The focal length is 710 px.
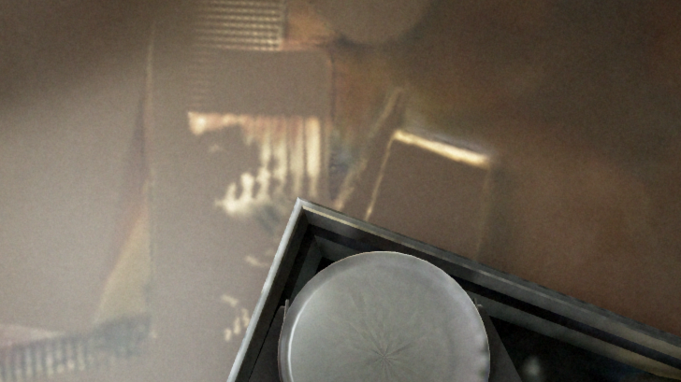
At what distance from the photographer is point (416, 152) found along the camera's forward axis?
0.886ft

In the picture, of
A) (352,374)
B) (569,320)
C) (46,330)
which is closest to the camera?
(352,374)

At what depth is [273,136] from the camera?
0.272 metres

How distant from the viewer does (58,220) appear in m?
0.267

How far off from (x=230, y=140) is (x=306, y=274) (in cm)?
7.6

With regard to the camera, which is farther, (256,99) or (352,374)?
(256,99)

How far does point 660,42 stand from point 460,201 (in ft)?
0.333

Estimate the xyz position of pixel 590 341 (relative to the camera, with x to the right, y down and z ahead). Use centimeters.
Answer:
(7.3, 4.4, 20.7)

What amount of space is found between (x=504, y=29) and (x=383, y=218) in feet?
0.291

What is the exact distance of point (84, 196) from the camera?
26.8cm

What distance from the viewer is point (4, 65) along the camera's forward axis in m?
0.278

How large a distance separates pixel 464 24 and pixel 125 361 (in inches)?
7.08

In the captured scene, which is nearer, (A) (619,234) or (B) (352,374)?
(B) (352,374)

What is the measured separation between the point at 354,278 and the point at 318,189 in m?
0.171

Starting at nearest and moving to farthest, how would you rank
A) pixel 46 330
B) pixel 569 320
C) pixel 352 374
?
pixel 352 374
pixel 569 320
pixel 46 330

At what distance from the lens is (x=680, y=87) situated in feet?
0.898

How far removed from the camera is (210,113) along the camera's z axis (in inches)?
10.78

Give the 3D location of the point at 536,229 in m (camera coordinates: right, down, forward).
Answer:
(0.073, 0.014, 0.264)

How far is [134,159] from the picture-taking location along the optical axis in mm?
271

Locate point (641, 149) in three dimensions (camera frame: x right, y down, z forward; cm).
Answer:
(11.4, -1.6, 26.9)

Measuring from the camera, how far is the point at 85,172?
10.64 inches

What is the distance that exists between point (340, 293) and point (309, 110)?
7.17 inches

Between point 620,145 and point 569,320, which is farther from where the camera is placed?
point 620,145
